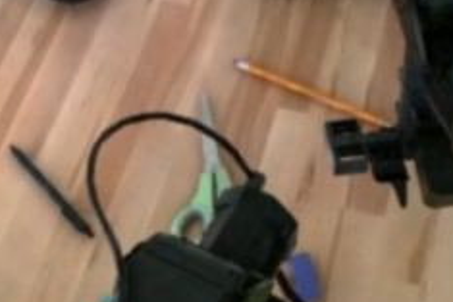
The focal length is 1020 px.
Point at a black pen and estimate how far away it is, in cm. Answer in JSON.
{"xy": [35, 172], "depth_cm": 102.7}
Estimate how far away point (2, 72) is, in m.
1.122
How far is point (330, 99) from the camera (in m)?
1.071
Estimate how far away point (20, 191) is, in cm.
102.6
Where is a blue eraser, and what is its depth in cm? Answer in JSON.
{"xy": [309, 287], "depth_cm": 93.9}
